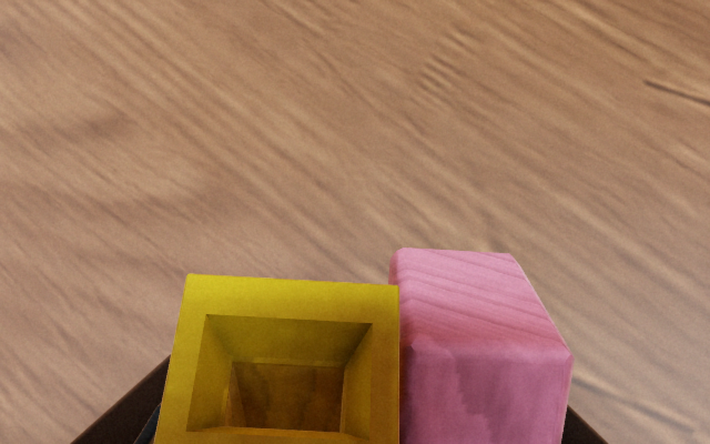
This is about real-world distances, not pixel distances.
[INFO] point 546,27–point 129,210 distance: 3.8 inches
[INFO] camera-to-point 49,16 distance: 6.9 inches
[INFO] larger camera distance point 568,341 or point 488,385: point 568,341
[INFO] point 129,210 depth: 6.1 inches
